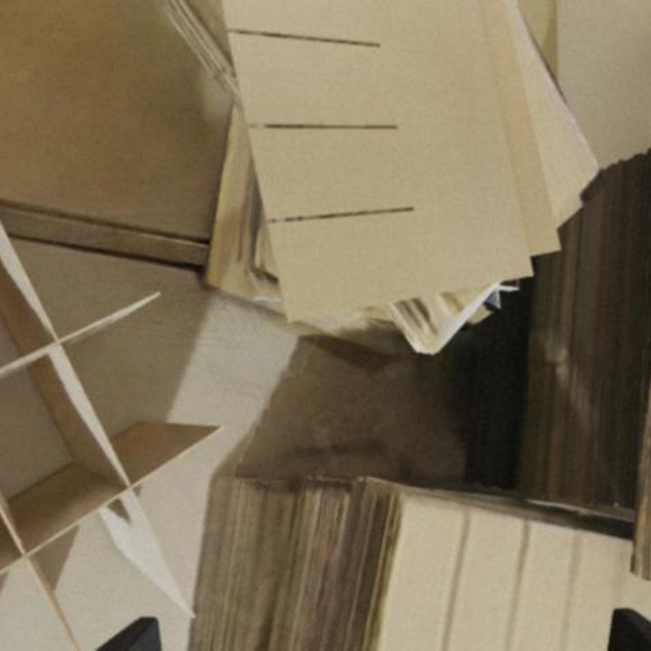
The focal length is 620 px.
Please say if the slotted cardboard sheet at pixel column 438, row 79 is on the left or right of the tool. right
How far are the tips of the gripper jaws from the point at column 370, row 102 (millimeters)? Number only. 334
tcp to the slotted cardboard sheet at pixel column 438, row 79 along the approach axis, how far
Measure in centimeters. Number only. 36.0
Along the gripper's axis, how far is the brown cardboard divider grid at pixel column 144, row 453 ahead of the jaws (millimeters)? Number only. 245
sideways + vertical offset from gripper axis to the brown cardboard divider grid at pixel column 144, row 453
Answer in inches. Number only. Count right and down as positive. (-5.5, 4.1)
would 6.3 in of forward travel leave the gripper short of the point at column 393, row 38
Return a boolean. true
